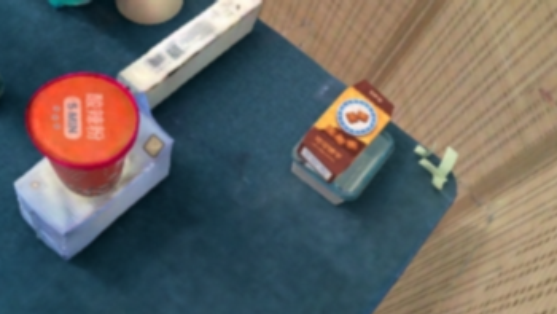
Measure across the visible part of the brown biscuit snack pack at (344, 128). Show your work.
Physical size ≈ 7.7 cm
Opposite edges: (326, 112), (365, 147)
Size in pixels = √((365 − 326)² + (147 − 112)²) = 52 px
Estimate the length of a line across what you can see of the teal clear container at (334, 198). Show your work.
Physical size ≈ 8.7 cm
Opposite edges: (293, 166), (338, 202)
Size in pixels = √((338 − 293)² + (202 − 166)²) = 58 px
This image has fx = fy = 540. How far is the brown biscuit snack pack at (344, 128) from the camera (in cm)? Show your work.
Distance from the camera = focal length × physical size ÷ size in pixels = 540 × 7.7 ÷ 52 = 80.0 cm
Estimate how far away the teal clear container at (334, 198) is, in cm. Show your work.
Distance from the camera = focal length × physical size ÷ size in pixels = 540 × 8.7 ÷ 58 = 81.0 cm
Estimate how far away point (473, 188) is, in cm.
119.4
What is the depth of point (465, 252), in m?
1.021
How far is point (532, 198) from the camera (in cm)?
92.5
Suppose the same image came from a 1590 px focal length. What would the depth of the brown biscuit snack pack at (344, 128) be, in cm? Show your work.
Distance from the camera = focal length × physical size ÷ size in pixels = 1590 × 7.7 ÷ 52 = 235.4 cm
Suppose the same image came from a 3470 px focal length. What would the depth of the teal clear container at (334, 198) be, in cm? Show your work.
Distance from the camera = focal length × physical size ÷ size in pixels = 3470 × 8.7 ÷ 58 = 520.5 cm
